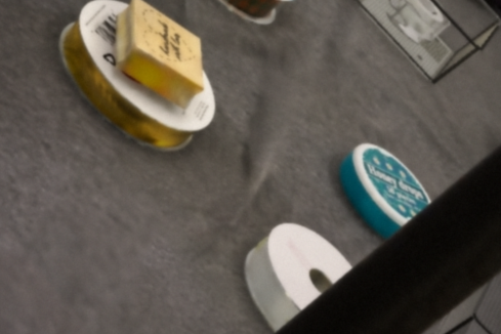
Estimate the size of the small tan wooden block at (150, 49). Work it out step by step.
Physical span ≈ 6.1 cm
Edge pixels: (115, 26), (203, 84)
Span in pixels = √((203 - 115)² + (84 - 26)²) = 105 px
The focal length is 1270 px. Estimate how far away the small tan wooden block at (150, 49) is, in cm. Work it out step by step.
Depth = focal length × physical span / span in pixels = 1270 × 6.1 / 105 = 73.8 cm
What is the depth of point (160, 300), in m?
0.639
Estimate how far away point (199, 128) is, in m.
0.738
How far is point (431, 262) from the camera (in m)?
0.293
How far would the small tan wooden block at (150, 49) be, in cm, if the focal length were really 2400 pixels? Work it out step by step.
Depth = focal length × physical span / span in pixels = 2400 × 6.1 / 105 = 139.4 cm
